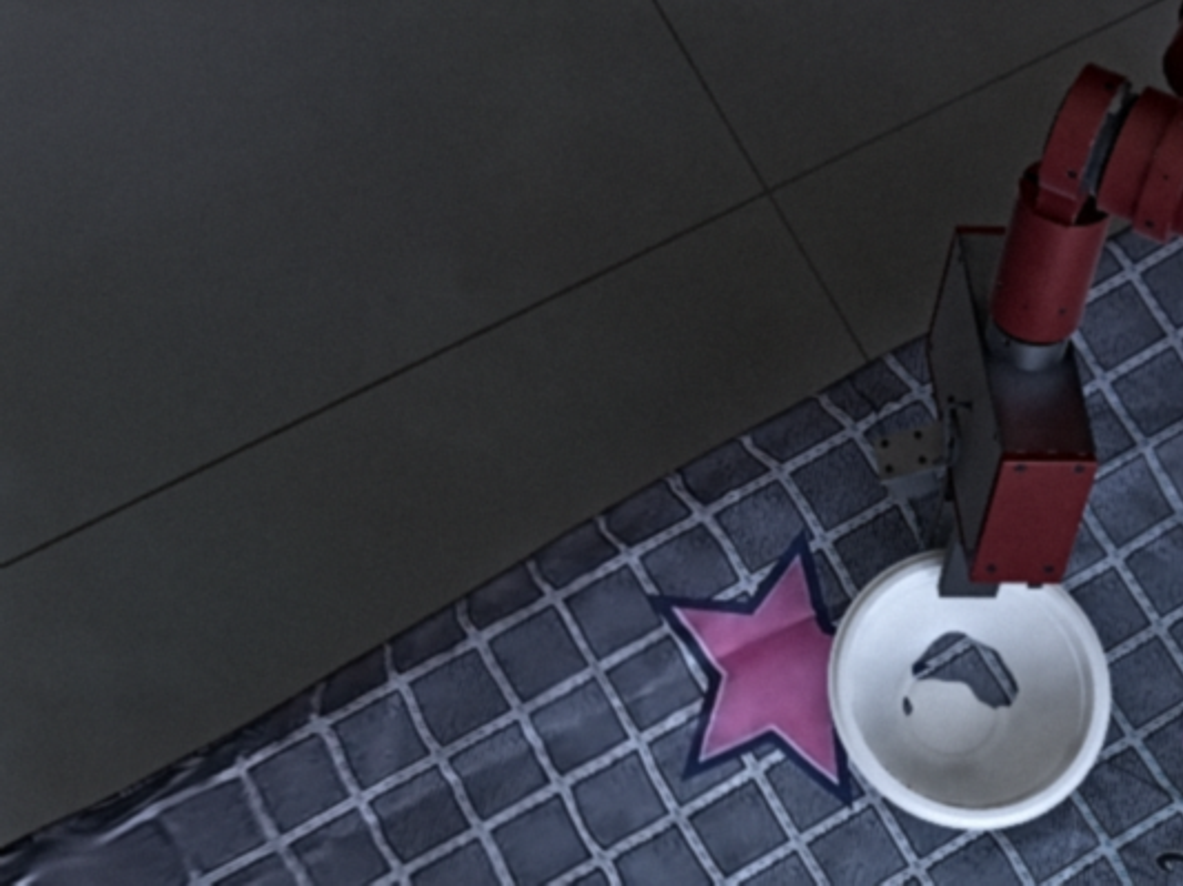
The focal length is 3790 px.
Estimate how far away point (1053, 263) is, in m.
1.66
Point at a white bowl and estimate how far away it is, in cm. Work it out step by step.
Position in the image: (895, 618)
Edge pixels: (830, 650), (1105, 738)
Size in the image = √((1105 - 830)² + (738 - 650)²) = 289 px
True size ≈ 13.9 cm
Distance = focal length × true size / size in the image = 3790 × 13.9 / 289 = 182.3 cm
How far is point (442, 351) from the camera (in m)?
2.46
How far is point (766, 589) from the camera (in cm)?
184.9
